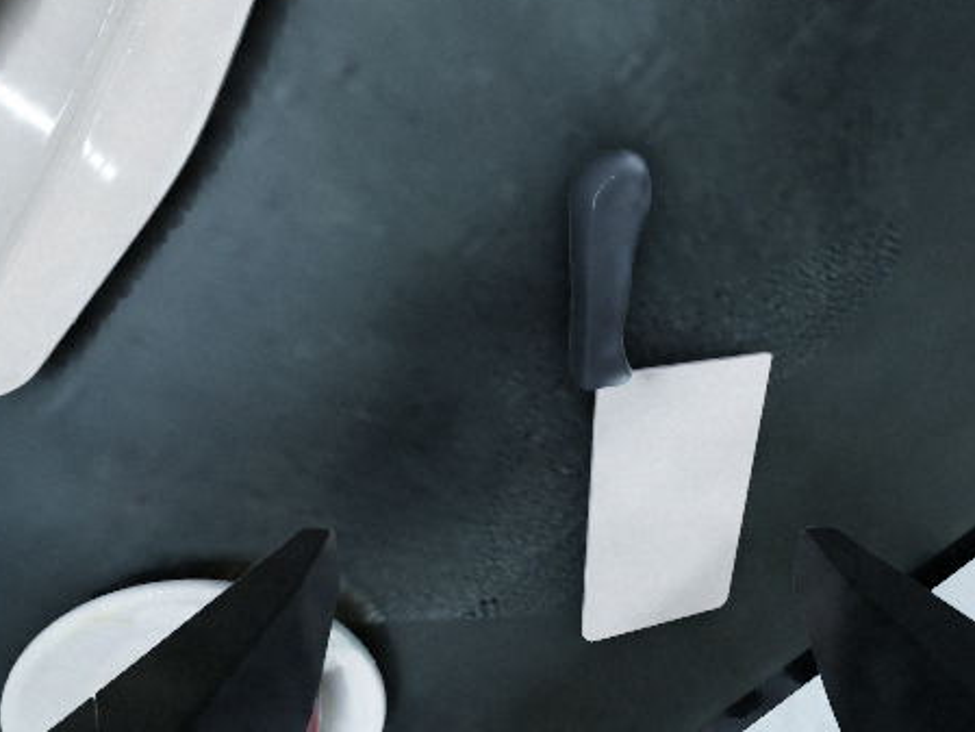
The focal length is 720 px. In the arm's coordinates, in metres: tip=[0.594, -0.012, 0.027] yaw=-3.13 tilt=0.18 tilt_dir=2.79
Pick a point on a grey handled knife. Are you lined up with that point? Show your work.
Grey handled knife: at (659, 500)
Where the gripper would land: (493, 311)
Gap right in the picture ≈ 0.043 m
Gap up in the picture ≈ -0.058 m
Picture right, in the arm's axes = (cos(yaw), sin(yaw)) = (cos(-3.13), sin(-3.13)) = (-1.000, -0.012)
Picture up, in the arm's axes = (-sin(yaw), cos(yaw)) = (0.012, -1.000)
Move = gap right × picture right + gap up × picture up = 0.043 × (-1.000, -0.012) + (-0.058) × (0.012, -1.000) = (-0.044, 0.057) m
New position = tip + move = (0.594, -0.012) + (-0.044, 0.057) = (0.550, 0.045) m
Length of the move = √((-0.044)² + 0.057²) = 0.072 m
Lined up (within 0.02 m)? 0.072 ≥ 0.02, so no
